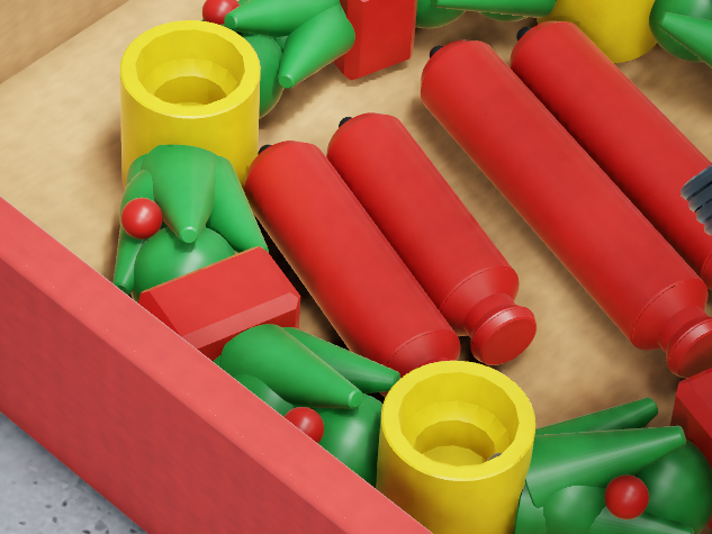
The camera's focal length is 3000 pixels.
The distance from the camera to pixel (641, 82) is 55.7cm.
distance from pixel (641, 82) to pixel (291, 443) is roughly 14.3cm
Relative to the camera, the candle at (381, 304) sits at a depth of 49.7cm.
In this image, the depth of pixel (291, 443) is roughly 44.4cm.
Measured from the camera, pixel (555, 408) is 50.4cm away.
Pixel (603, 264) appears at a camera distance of 50.8cm.
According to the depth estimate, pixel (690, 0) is 54.6cm from the camera.
